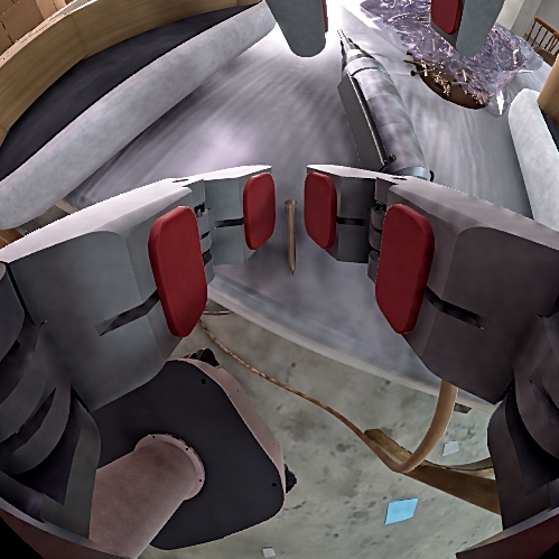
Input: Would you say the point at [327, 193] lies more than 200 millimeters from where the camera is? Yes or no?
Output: No.
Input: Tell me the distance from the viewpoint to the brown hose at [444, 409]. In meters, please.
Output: Approximately 0.112 meters.
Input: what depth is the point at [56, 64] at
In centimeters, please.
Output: Approximately 13.8 centimeters.
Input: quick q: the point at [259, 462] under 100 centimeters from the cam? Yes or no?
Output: Yes.
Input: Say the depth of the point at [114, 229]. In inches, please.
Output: Approximately 1.6 inches.
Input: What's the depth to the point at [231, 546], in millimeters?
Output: Approximately 637 millimeters.
